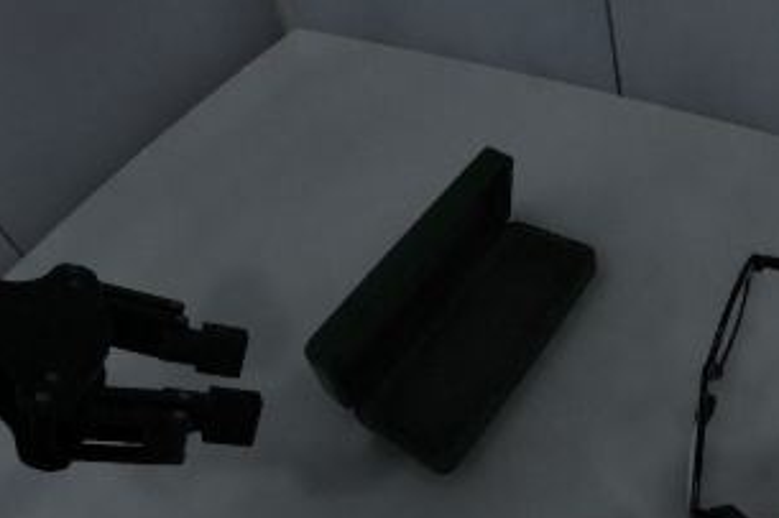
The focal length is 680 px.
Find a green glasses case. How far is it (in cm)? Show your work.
Pixel: (458, 353)
Edges: (390, 250), (525, 373)
Span in the image = √((525 - 390)² + (373 - 250)²) = 183 px
Real span ≈ 9.9 cm
Distance = focal length × real span / span in the image = 680 × 9.9 / 183 = 36.8 cm
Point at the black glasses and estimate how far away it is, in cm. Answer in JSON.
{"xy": [703, 399], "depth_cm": 27.4}
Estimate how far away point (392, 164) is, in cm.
52.7
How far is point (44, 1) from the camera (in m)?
0.53
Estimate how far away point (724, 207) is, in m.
0.42
